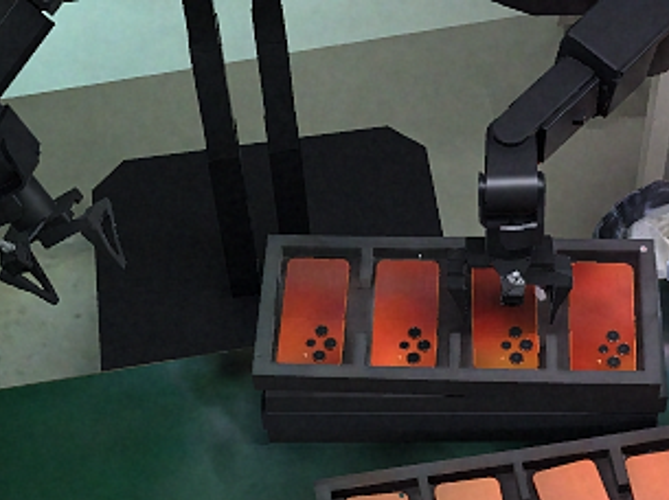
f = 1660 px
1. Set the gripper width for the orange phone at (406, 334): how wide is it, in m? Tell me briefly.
Roughly 0.08 m.
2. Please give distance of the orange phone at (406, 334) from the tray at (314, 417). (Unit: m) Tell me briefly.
Around 0.15 m.
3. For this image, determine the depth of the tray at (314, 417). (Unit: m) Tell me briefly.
Around 2.04 m.
